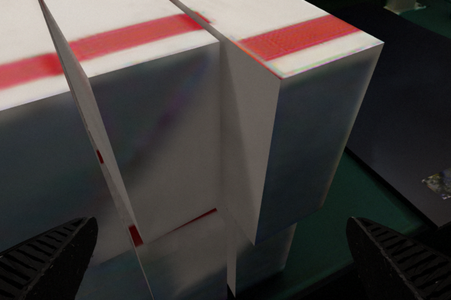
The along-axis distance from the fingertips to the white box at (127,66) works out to 2.1 centimetres.
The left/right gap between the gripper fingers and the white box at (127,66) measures 4.0 centimetres left.
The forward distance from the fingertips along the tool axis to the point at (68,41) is 4.1 centimetres.
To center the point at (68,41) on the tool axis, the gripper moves 7.2 centimetres left and 5.7 centimetres up.
